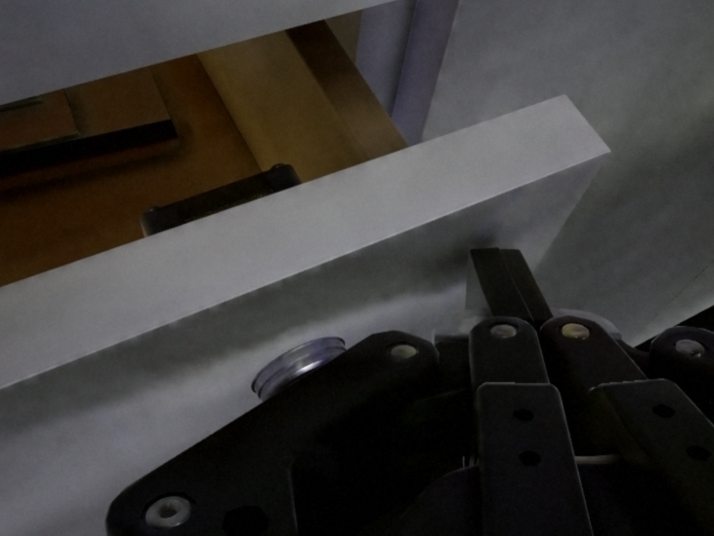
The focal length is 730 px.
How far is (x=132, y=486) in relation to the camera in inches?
3.62

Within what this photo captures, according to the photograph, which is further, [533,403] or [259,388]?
[259,388]

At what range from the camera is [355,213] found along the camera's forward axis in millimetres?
145

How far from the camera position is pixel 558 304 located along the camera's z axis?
54.8 cm

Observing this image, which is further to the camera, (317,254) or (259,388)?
(259,388)

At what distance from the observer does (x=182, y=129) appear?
0.281 meters

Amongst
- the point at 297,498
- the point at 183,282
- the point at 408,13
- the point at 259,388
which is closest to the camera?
the point at 297,498

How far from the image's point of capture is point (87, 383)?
0.436 ft

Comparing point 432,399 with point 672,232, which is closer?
point 432,399

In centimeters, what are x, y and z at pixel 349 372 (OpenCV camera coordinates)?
(-0.1, 1.6, 11.5)

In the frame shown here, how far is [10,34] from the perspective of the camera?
4.68 inches

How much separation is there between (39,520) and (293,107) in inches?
5.04

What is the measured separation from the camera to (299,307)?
0.150m

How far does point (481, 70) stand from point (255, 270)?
13.5cm

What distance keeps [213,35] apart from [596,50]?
0.566ft

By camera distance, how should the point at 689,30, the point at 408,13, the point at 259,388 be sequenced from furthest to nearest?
the point at 689,30 > the point at 408,13 > the point at 259,388

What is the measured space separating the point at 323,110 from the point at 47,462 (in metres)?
0.106

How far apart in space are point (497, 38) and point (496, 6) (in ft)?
0.048

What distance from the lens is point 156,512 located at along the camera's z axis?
0.087m

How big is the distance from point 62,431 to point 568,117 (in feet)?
0.416

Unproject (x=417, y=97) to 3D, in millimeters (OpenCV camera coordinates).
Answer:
(20, -58, 246)

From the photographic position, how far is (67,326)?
12.7 centimetres

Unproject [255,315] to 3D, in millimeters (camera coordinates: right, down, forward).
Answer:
(-20, 9, 143)
